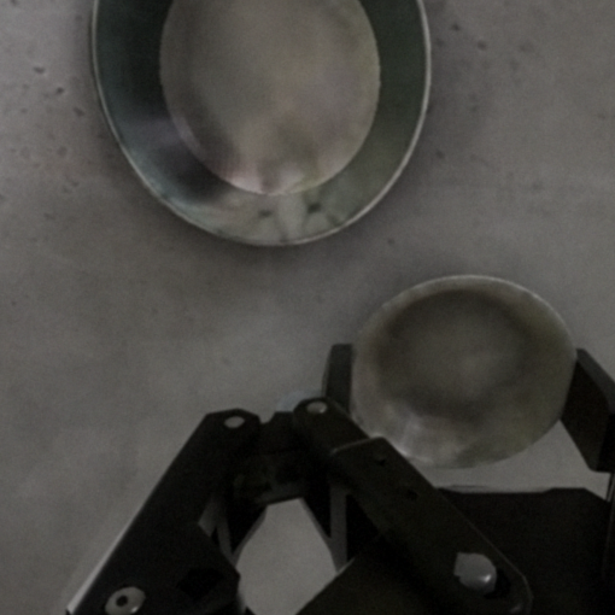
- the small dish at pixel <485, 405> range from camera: 170 mm
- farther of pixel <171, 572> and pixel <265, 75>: Pixel <265, 75>
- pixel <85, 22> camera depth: 171 mm
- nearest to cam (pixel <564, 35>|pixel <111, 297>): Pixel <564, 35>
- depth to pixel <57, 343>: 204 mm
